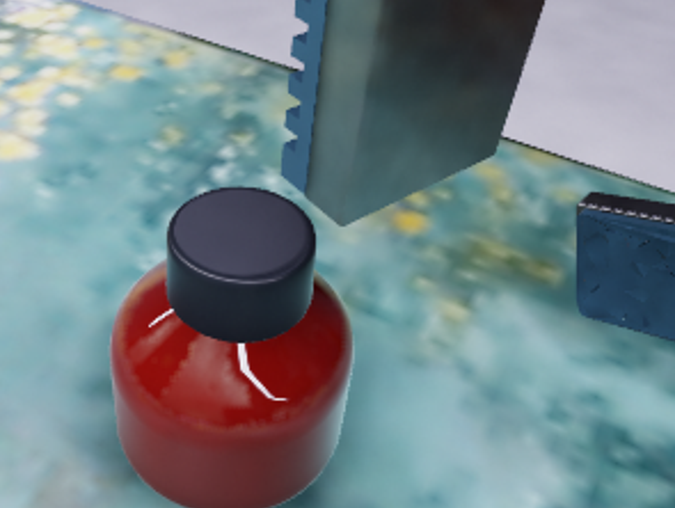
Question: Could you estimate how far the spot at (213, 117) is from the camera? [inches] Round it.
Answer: 10 inches

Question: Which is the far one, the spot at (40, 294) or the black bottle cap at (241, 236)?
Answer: the spot at (40, 294)

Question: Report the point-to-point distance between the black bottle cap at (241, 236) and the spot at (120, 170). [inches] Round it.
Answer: 4 inches

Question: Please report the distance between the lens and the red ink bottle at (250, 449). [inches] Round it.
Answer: 5 inches

